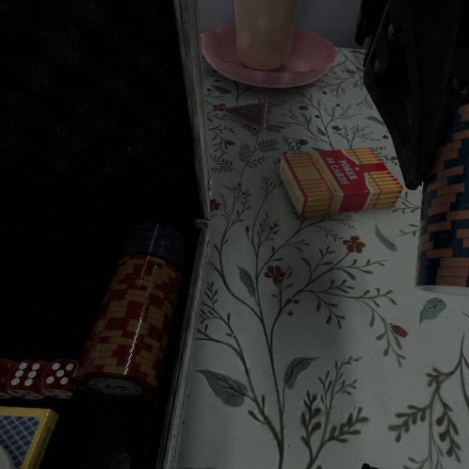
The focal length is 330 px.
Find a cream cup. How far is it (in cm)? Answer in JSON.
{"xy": [269, 6], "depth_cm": 40.0}
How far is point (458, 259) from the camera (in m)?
0.114
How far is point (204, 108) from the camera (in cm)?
17.4
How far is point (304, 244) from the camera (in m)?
0.260
